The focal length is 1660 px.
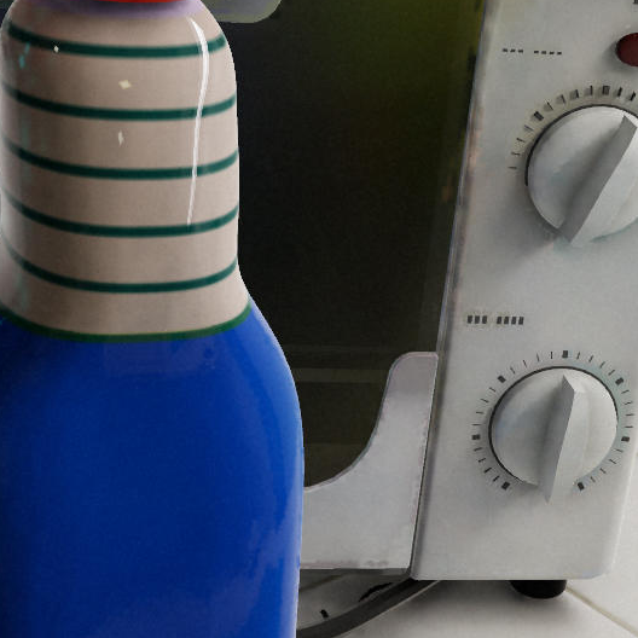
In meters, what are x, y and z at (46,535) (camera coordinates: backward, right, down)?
(-0.286, -0.046, 0.037)

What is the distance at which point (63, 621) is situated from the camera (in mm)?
289

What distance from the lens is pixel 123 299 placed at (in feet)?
0.918

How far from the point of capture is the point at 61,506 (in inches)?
11.24

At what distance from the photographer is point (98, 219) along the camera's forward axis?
10.93 inches

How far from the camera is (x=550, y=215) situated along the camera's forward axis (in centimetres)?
42.2

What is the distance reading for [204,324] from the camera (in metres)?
0.287

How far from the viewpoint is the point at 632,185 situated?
1.377 ft

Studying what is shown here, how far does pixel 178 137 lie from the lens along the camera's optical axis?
0.282m

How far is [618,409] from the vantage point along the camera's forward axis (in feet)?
1.483
